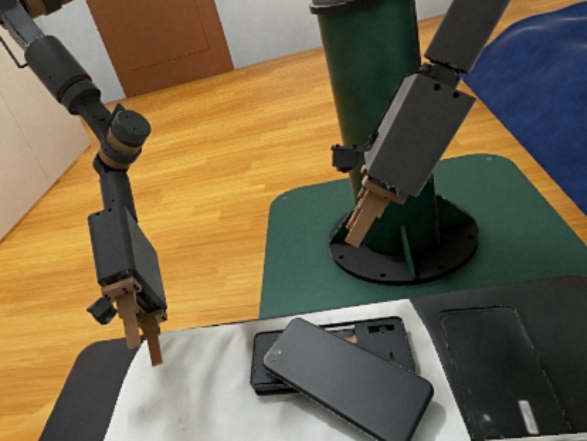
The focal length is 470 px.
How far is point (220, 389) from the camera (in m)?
0.554
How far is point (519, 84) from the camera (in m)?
1.555
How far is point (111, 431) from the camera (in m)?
0.548
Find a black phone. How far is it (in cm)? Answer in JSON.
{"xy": [386, 416], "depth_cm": 44.4}
